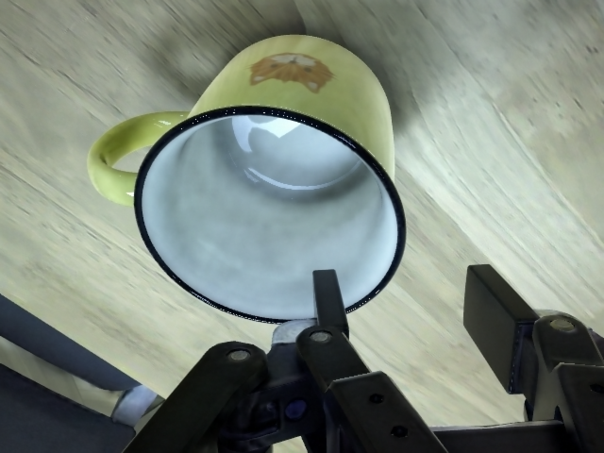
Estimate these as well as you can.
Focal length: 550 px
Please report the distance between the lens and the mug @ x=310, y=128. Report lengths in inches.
About 9.8 inches.

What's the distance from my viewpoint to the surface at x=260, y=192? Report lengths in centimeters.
Somewhere near 27.0 centimeters.

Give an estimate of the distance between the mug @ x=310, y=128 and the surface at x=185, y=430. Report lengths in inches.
My estimate is 6.8 inches.

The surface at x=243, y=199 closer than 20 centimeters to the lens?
no

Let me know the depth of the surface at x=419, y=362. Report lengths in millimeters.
I'd say 358 millimeters.

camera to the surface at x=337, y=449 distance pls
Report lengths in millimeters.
Close to 101 millimeters.

